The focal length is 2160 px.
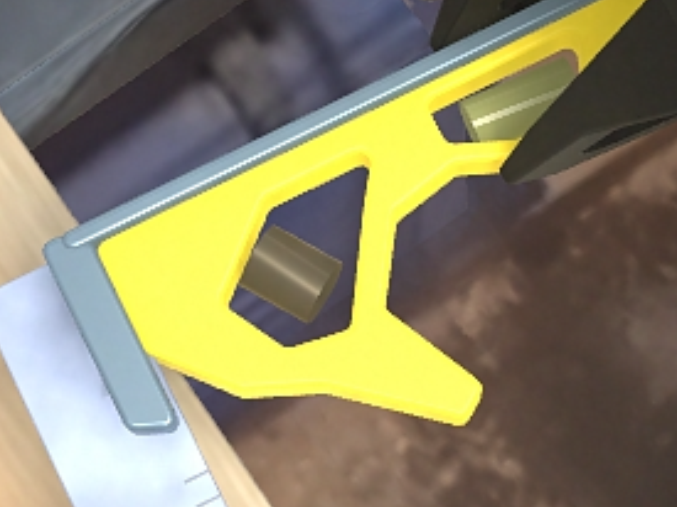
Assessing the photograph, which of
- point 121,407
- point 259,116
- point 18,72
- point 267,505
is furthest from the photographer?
point 259,116

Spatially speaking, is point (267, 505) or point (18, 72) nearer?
point (267, 505)

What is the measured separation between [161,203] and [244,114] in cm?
73.3

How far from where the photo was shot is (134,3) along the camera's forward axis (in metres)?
0.54

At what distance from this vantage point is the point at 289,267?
0.39 m

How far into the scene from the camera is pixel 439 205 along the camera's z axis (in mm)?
1321

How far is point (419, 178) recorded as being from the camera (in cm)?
39.3

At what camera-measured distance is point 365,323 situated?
1.273 feet

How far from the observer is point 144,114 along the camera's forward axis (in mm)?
1125

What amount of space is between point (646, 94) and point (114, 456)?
0.393 feet

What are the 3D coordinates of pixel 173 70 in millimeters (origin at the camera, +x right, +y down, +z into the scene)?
(-86, -96, 1130)

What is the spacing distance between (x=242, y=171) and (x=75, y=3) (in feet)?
0.53

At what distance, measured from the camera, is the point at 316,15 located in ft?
3.71

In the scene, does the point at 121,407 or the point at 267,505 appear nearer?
the point at 121,407

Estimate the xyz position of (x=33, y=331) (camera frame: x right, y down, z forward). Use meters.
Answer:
(-0.056, 0.014, 0.395)

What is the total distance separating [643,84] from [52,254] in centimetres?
11.6

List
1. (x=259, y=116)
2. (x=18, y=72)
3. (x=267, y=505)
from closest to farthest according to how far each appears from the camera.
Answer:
(x=267, y=505)
(x=18, y=72)
(x=259, y=116)

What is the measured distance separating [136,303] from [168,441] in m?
0.03

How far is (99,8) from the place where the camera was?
21.31 inches

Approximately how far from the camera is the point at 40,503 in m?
0.49

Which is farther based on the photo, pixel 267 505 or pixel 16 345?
pixel 267 505

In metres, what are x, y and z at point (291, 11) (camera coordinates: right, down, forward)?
(-0.025, -0.127, 1.134)
